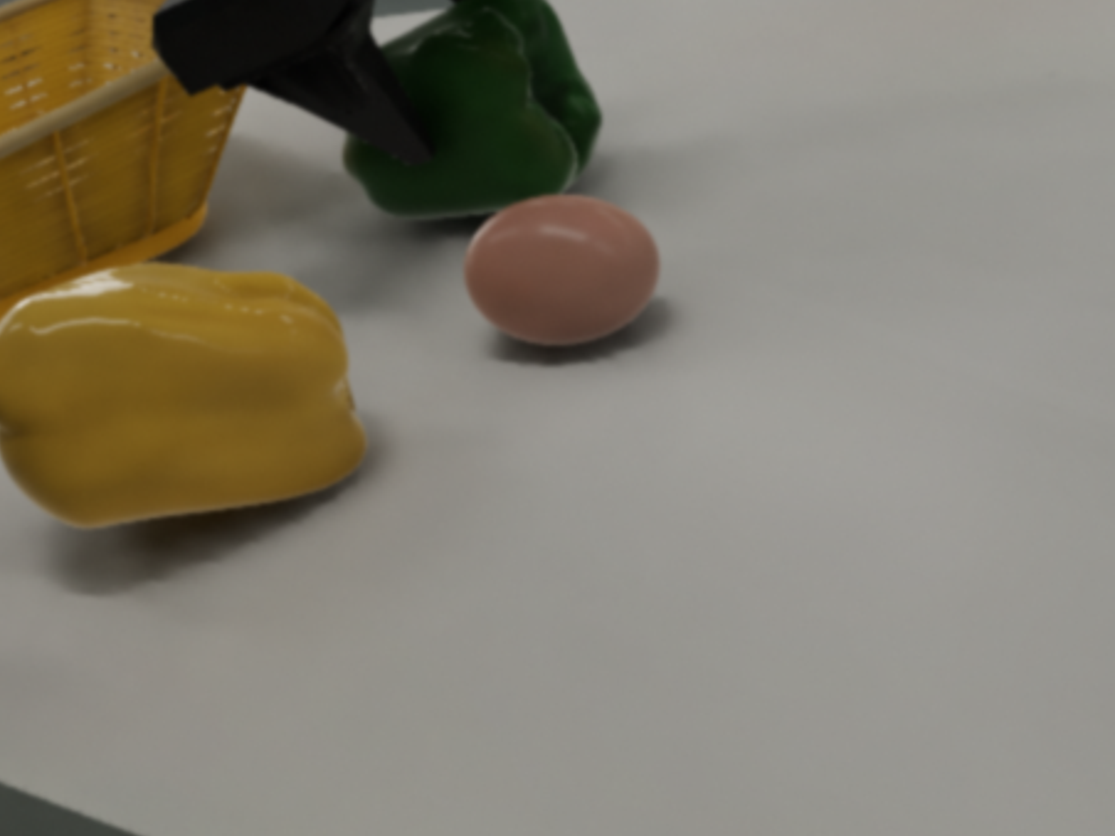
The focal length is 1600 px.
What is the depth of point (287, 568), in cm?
40.3
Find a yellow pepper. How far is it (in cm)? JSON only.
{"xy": [205, 366], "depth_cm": 40.4}
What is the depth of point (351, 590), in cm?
38.5
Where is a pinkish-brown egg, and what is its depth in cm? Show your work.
Pixel: (531, 267)
Opposite edges: (464, 270), (661, 270)
Size in pixels = 661 - 464 = 197 px
Physical size ≈ 5.8 cm
Distance = focal length × physical size / size in pixels = 1600 × 5.8 / 197 = 47.1 cm
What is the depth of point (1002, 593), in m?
0.31
